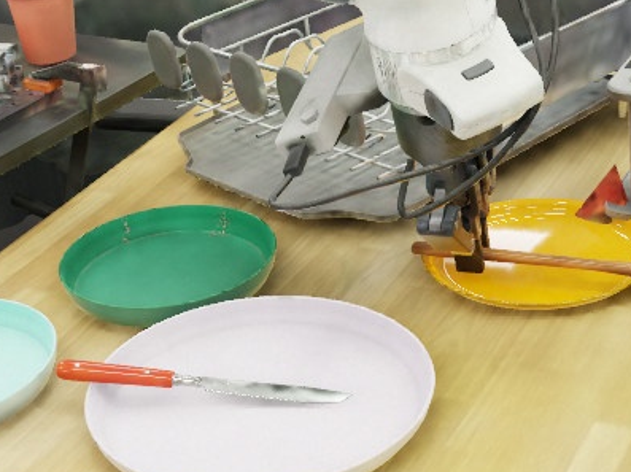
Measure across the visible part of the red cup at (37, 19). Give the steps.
Physical size ≈ 6.6 cm
Edges: (14, 20), (74, 19)
Size in pixels = √((74 - 14)² + (20 - 19)²) = 60 px
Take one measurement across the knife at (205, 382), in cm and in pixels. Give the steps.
Physical size ≈ 21.0 cm
Edges: (55, 368), (349, 396)
Size in pixels = √((349 - 55)² + (396 - 368)²) = 295 px
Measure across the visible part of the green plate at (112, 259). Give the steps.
Physical size ≈ 18.4 cm
Edges: (65, 291), (273, 231)
Size in pixels = √((273 - 65)² + (291 - 231)²) = 216 px
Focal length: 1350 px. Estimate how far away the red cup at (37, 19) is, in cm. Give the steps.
Distance from the camera = focal length × physical size / size in pixels = 1350 × 6.6 / 60 = 148.5 cm
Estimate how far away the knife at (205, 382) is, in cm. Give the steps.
Distance from the camera = focal length × physical size / size in pixels = 1350 × 21.0 / 295 = 96.1 cm
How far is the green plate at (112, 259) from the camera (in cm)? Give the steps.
Distance from the camera = focal length × physical size / size in pixels = 1350 × 18.4 / 216 = 115.0 cm
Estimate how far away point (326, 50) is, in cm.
101.4
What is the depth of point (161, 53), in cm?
126.3
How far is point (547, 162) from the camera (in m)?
1.220
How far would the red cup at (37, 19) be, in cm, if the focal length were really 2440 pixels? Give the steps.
Distance from the camera = focal length × physical size / size in pixels = 2440 × 6.6 / 60 = 268.4 cm
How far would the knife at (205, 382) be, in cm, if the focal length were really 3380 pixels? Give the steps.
Distance from the camera = focal length × physical size / size in pixels = 3380 × 21.0 / 295 = 240.6 cm
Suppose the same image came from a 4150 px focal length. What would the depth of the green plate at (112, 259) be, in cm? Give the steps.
Distance from the camera = focal length × physical size / size in pixels = 4150 × 18.4 / 216 = 353.5 cm
